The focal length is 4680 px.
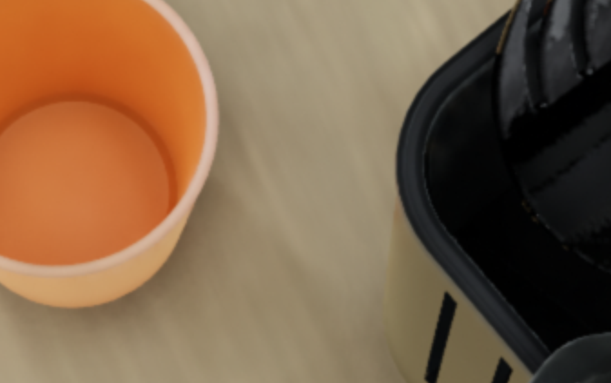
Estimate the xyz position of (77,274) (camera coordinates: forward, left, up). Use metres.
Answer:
(0.583, 0.029, -0.010)

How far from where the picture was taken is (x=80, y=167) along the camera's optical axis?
637mm

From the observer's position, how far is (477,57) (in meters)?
0.530

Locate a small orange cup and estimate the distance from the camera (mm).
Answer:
[75,182], 636 mm

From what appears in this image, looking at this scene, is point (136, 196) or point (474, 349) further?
point (136, 196)

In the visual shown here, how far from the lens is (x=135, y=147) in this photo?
0.638m

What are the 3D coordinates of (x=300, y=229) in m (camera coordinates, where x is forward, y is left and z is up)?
(0.639, 0.001, -0.005)

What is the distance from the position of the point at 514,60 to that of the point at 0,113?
124 millimetres

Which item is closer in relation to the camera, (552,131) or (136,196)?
(552,131)

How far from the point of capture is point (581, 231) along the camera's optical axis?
0.546 m

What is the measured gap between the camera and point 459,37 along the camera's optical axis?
644 millimetres

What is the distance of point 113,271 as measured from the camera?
59.0 cm

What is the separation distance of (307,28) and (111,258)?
73 millimetres

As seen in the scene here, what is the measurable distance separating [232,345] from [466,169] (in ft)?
0.195

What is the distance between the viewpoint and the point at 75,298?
24.34 inches

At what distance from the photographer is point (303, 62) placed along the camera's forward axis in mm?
643

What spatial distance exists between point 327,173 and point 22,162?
42mm
